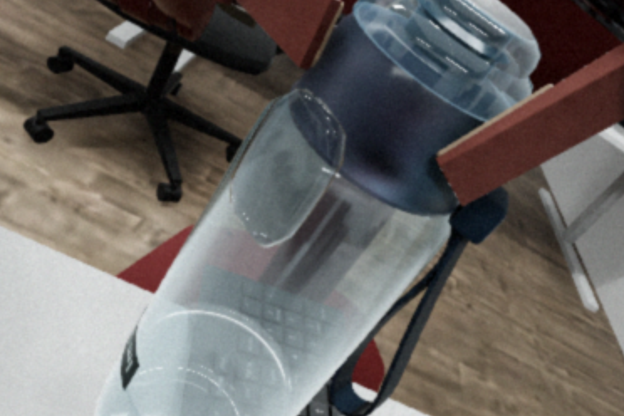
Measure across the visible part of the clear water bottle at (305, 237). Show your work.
Real size ≈ 9.6 cm
Edges: (219, 182), (429, 317)
Size in the image = √((429 − 219)² + (317 − 182)²) = 250 px
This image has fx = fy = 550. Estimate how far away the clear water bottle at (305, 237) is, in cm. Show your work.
Distance = focal length × real size ÷ size in the image = 550 × 9.6 ÷ 250 = 21.1 cm
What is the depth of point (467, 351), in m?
1.94
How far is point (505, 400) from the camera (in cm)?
186.0
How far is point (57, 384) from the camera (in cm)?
33.9
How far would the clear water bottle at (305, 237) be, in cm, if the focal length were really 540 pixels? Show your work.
Distance = focal length × real size ÷ size in the image = 540 × 9.6 ÷ 250 = 20.7 cm
